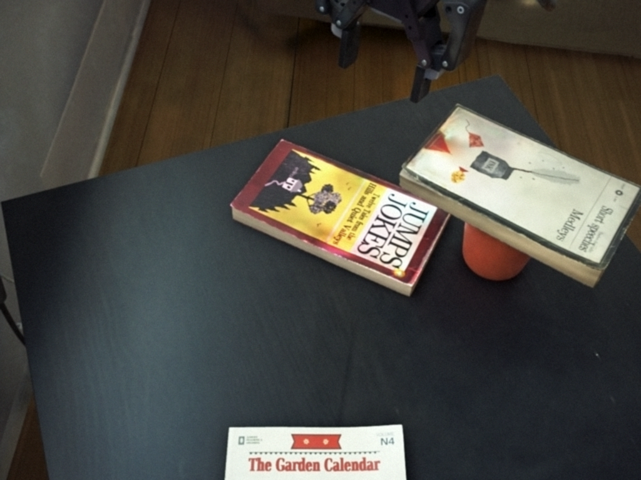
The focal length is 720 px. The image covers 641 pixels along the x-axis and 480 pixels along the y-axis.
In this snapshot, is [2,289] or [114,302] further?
[2,289]

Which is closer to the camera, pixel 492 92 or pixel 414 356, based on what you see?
pixel 414 356

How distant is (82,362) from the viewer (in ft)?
1.96

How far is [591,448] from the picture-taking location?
566mm

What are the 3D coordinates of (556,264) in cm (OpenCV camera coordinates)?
(18.2, 1.9, 55.8)

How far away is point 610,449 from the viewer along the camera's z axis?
565mm

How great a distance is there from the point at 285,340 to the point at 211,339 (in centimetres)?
6.3

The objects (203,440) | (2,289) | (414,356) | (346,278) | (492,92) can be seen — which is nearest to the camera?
(203,440)

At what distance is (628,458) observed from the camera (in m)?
0.56

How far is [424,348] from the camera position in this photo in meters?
0.61

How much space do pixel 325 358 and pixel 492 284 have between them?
17.0 centimetres

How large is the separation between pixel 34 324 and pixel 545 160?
45.5 centimetres

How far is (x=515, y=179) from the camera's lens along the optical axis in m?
0.60

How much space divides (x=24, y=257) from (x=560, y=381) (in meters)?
0.48

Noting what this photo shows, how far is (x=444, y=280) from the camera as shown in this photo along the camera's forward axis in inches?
25.80

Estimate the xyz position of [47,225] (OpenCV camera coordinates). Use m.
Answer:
(-0.256, -0.014, 0.680)

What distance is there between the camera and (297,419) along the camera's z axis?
57.3 centimetres
